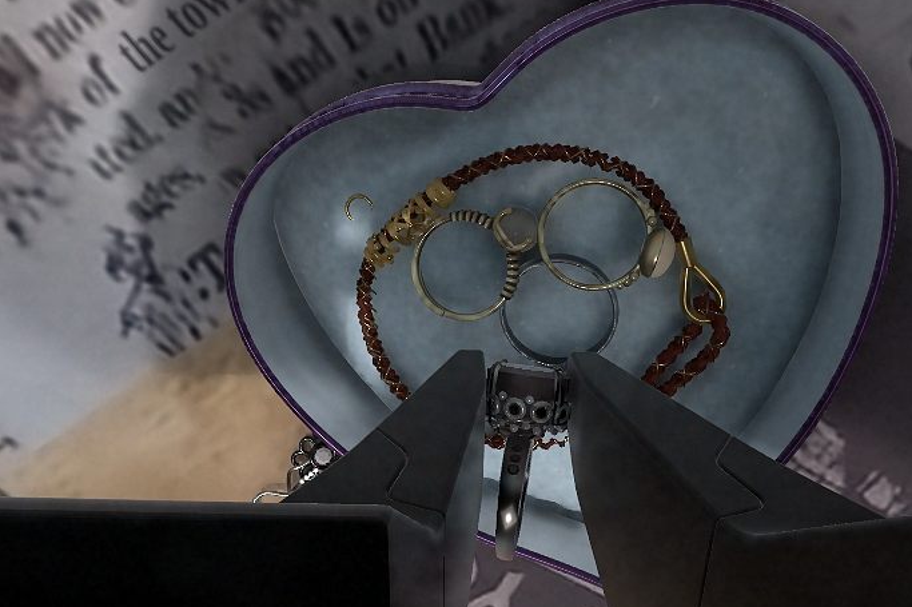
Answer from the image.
The in-plane displacement between the gripper axis and the purple heart-shaped box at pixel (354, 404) amounts to three centimetres to the left and two centimetres down.
For the jaws to point directly at the gold ring at pixel (648, 260), the camera frame direction is up.
The end effector reaches the red braided bracelet with its fingertips after moving three centimetres to the right, one centimetre up and one centimetre forward.
